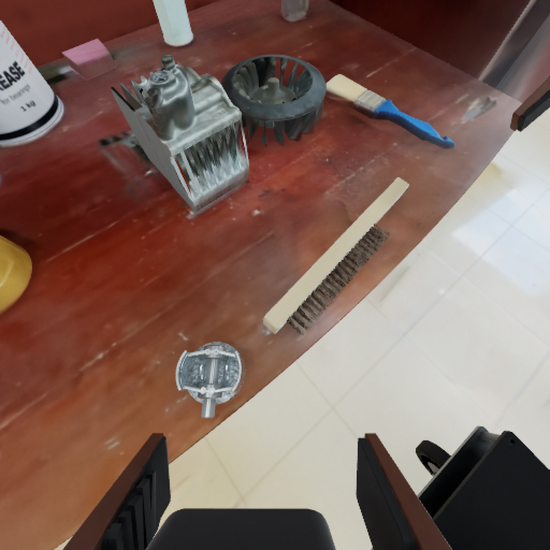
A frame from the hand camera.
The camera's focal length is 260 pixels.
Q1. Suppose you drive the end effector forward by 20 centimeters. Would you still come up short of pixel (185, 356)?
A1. no

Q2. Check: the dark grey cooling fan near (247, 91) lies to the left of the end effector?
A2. yes

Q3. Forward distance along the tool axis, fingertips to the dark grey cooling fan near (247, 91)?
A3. 10.7 inches

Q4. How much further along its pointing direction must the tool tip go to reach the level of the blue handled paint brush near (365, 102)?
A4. 11.6 inches

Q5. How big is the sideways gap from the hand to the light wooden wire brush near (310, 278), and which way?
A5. 1.5 inches right

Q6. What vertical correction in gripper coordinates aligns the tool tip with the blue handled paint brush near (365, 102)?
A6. 11.3 inches up

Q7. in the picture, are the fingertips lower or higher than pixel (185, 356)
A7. lower

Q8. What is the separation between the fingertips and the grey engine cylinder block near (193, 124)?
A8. 9.9 inches

